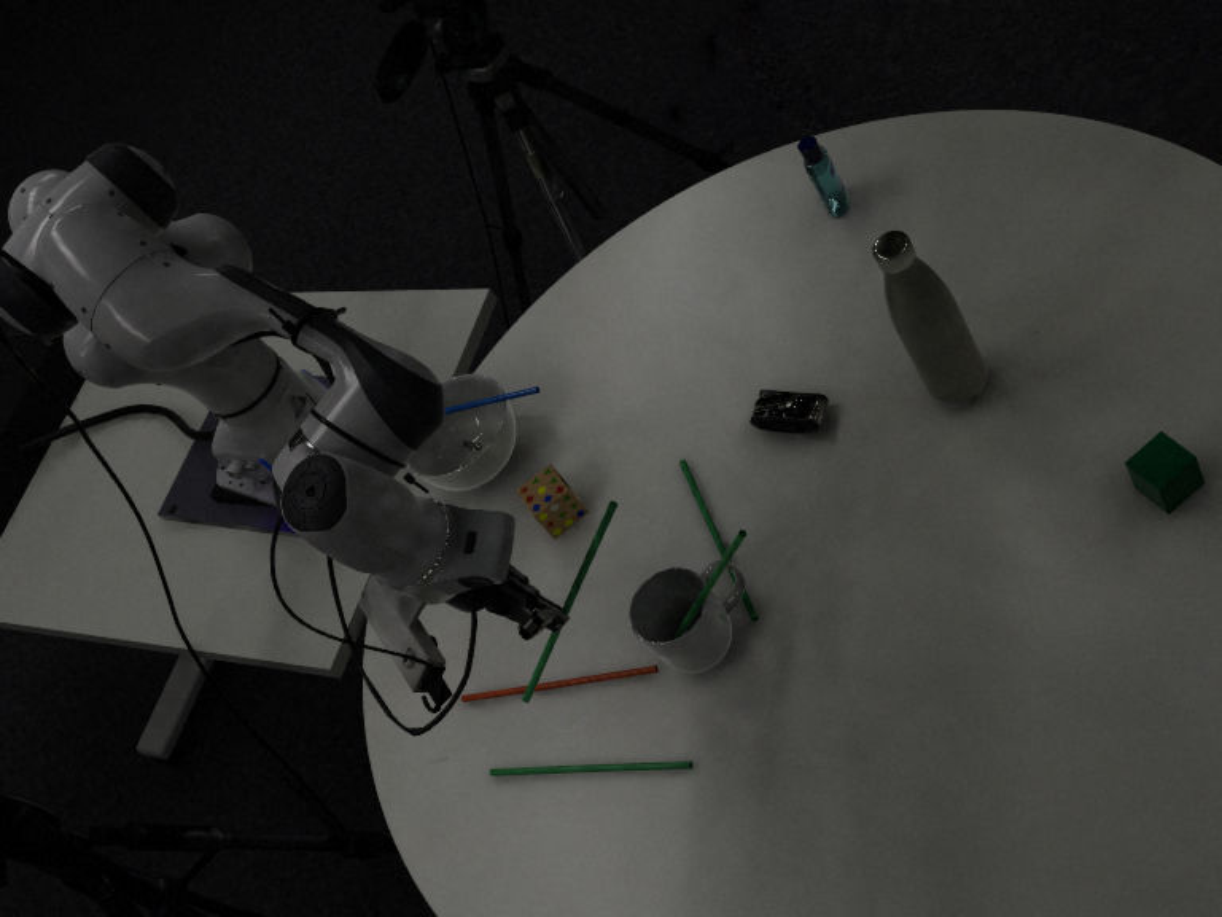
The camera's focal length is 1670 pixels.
> Is the breadth of the bottle near (949, 360) smaller than 0.04 m? Yes or no?
no
> Is it the green block near (1170, 472) or the small teal bottle near (831, 185) that's farther from the camera? Answer in a sentence.
It would be the small teal bottle.
> What's the minimum gripper opening that fits around the patterned cube near (564, 502)? (Unit: meters) Tell me briefly.
About 0.07 m, judging by the image.
> How far back from the lens is the patterned cube near (564, 502)? (Unit: meters) Tell me briefly.
1.97 m from the camera.
